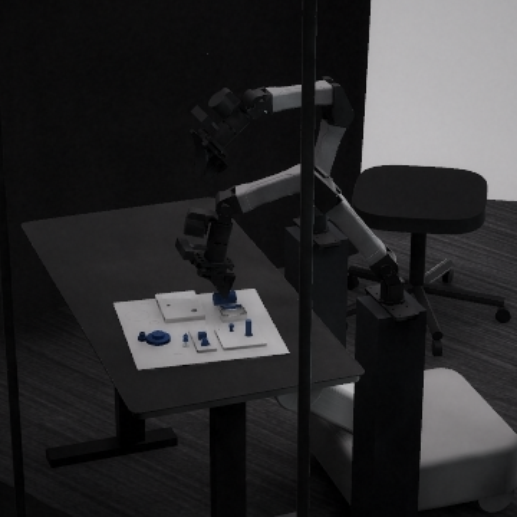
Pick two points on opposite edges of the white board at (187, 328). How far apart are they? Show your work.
Physical size ≈ 38.2 cm
Endpoints: (125, 335), (271, 319)
Size in pixels = √((271 - 125)² + (335 - 319)²) = 147 px
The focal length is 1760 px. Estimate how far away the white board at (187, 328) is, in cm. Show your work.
Distance from the camera = focal length · physical size / size in pixels = 1760 · 38.2 / 147 = 457.4 cm
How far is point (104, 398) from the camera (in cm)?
570.4
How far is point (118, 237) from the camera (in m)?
5.038
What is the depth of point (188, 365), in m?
4.327
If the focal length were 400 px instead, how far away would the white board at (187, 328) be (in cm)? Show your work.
Distance from the camera = focal length · physical size / size in pixels = 400 · 38.2 / 147 = 103.9 cm
